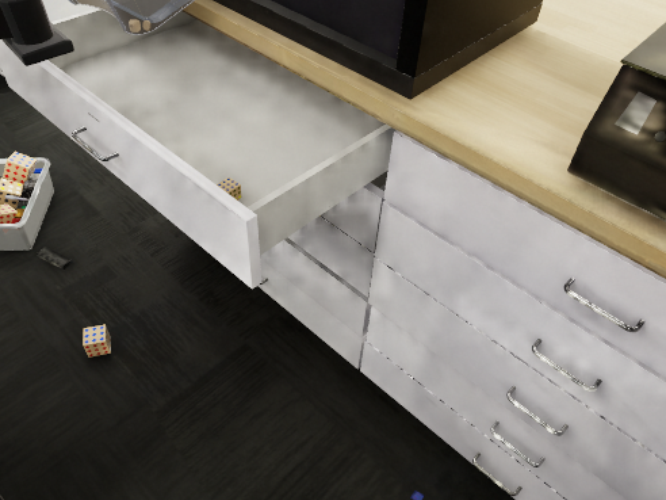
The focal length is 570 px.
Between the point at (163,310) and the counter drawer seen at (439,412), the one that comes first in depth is the counter drawer seen at (439,412).
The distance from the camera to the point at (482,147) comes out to 0.8 m.
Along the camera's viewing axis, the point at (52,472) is 1.3 m out.
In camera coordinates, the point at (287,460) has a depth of 1.3 m.
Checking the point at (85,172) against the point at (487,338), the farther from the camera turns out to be the point at (85,172).
